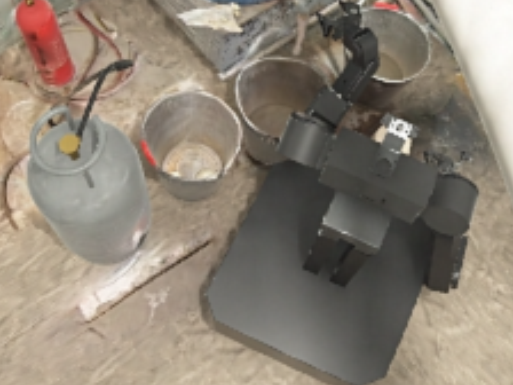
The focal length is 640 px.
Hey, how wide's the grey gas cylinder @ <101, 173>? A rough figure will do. 0.3 m
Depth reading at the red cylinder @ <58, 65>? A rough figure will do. 2.4 m
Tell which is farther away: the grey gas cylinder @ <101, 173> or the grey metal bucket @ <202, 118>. the grey metal bucket
